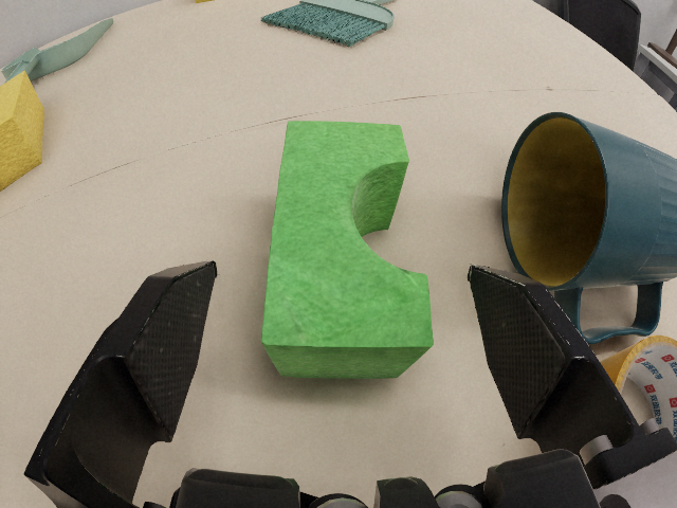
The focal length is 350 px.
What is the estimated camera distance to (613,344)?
14.5cm

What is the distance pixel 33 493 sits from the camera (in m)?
0.090

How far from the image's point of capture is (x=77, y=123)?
22.1cm

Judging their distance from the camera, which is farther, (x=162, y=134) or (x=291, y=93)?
(x=291, y=93)

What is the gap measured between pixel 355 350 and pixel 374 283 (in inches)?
0.84

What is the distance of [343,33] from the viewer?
0.937ft

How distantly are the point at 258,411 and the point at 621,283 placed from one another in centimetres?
17.2

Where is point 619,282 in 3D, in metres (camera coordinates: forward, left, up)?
(0.125, -0.130, -0.013)

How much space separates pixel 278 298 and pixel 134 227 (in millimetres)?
120

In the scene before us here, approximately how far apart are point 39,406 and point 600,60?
0.708 meters

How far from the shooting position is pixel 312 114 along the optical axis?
8.79 inches

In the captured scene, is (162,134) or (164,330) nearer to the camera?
(164,330)

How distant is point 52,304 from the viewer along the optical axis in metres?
0.141

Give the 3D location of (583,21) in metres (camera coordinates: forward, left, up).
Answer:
(0.563, -0.589, 0.559)

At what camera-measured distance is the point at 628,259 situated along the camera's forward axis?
0.110m

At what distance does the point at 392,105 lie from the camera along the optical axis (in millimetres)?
235

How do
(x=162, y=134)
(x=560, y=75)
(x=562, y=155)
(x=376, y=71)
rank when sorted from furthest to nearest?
(x=560, y=75)
(x=376, y=71)
(x=162, y=134)
(x=562, y=155)
